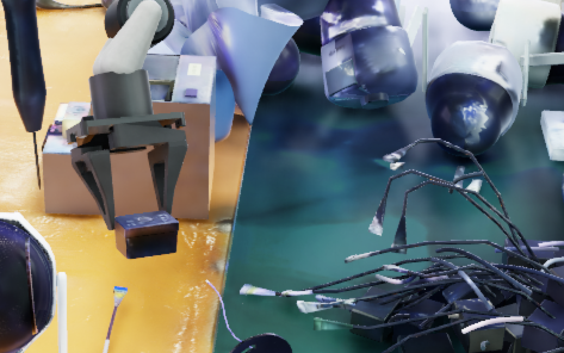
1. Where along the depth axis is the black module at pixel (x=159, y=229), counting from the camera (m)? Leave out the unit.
1.20
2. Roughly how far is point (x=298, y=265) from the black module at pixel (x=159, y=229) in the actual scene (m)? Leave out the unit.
0.27
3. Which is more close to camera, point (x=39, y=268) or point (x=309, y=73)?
point (x=39, y=268)
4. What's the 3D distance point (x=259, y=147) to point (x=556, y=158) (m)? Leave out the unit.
0.38
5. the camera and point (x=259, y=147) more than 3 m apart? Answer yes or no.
No
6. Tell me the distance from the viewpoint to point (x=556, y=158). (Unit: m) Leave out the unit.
1.66
